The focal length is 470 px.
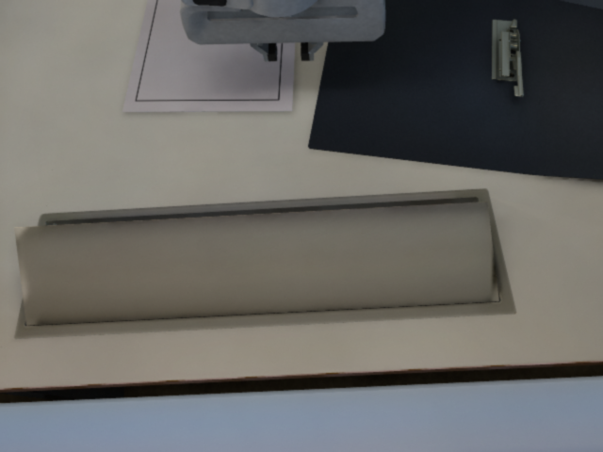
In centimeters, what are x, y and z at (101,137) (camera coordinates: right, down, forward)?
(-24.4, -10.9, 56.9)

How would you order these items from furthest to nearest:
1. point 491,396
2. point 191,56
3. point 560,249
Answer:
point 191,56 → point 560,249 → point 491,396

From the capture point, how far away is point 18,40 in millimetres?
641

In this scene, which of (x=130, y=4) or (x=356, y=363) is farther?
(x=130, y=4)

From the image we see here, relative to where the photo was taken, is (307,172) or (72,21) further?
(72,21)

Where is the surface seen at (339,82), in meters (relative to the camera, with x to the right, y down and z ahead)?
(0.048, -0.180, 0.585)

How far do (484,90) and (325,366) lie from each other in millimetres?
381

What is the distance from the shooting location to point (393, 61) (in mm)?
595

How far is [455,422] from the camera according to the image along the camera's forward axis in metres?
0.18

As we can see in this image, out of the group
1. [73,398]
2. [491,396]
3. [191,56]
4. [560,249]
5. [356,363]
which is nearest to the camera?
[491,396]

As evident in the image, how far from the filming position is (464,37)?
60.6cm

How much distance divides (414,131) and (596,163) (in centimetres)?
20.0

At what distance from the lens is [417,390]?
0.617ft

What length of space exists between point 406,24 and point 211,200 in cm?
35.1

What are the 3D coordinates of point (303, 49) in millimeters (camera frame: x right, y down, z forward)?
(3, -195, 516)

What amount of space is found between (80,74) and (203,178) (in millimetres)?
238

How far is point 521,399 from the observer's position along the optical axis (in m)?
0.18

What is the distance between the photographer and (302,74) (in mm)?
595

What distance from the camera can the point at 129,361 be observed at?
0.46m

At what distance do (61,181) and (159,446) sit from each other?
0.45 metres

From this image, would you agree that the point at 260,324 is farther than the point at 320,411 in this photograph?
Yes

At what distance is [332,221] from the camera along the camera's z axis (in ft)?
1.48

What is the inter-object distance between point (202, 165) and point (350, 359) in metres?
0.28
